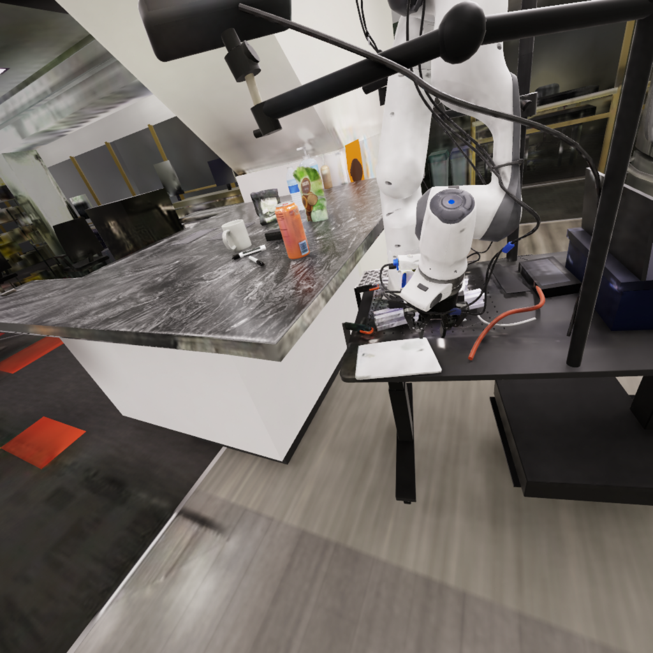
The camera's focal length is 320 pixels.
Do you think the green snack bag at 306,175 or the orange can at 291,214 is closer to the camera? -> It looks like the orange can is nearer.
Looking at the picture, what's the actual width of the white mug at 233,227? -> roughly 0.101 m
